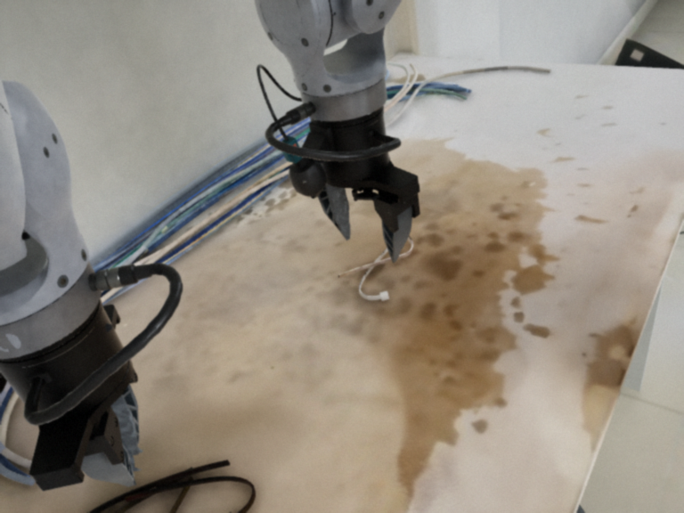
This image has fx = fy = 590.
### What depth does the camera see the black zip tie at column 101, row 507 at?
Roughly 46.3 cm.

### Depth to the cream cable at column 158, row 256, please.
72.3 cm or so.

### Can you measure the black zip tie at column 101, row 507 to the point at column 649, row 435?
Looks like 113.5 cm.

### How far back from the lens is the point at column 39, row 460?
Maybe 33.5 cm.

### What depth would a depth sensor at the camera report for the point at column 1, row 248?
The point at column 1, row 248 sits about 23.5 cm away.

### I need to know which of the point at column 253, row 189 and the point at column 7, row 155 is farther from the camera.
The point at column 253, row 189 is the more distant one.

